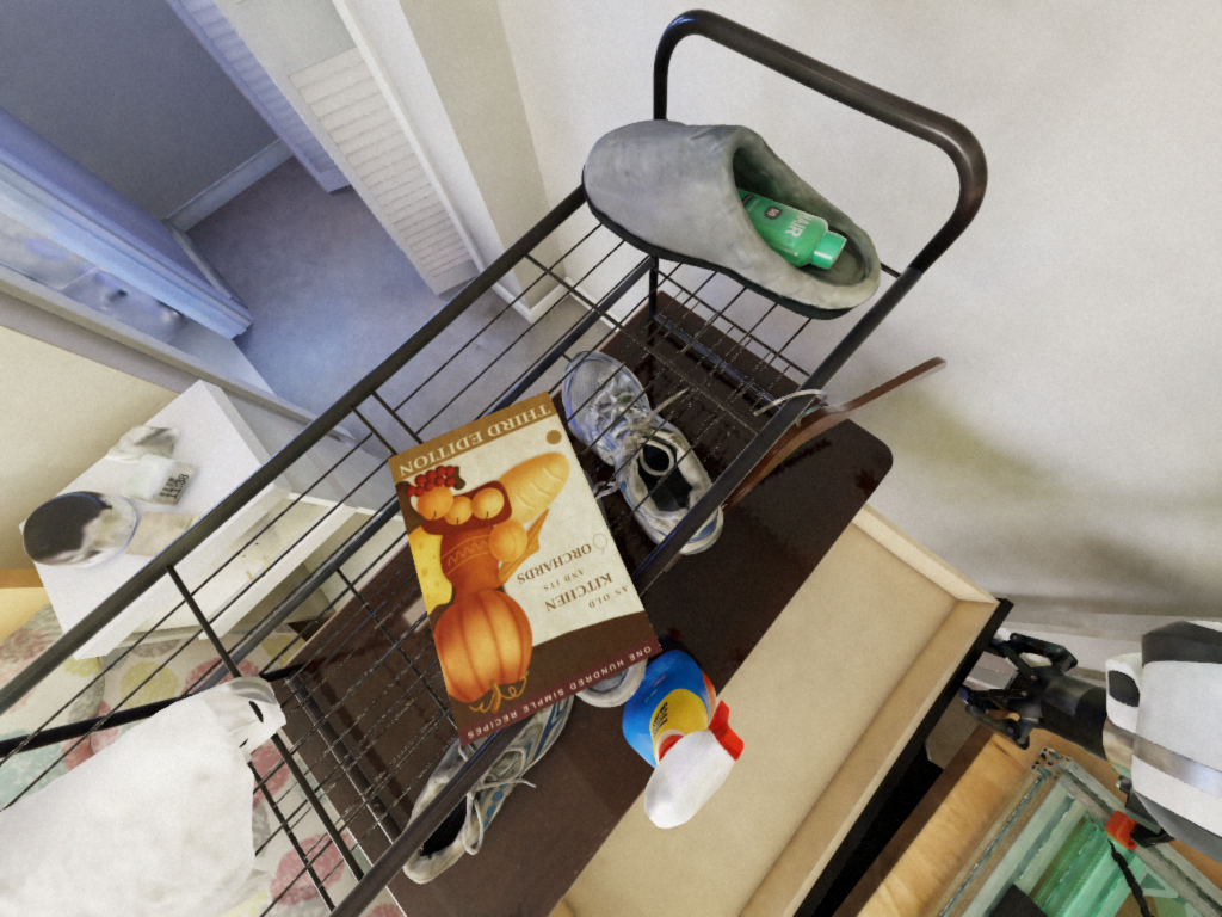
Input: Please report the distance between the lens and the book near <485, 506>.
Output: 271 mm
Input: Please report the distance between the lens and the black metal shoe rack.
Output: 240 mm
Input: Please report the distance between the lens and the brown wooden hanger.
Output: 369 mm
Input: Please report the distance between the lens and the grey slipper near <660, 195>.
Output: 298 mm
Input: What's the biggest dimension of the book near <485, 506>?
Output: 199 mm
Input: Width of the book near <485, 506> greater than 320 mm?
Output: no
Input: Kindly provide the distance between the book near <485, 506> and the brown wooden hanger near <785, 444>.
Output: 279 mm
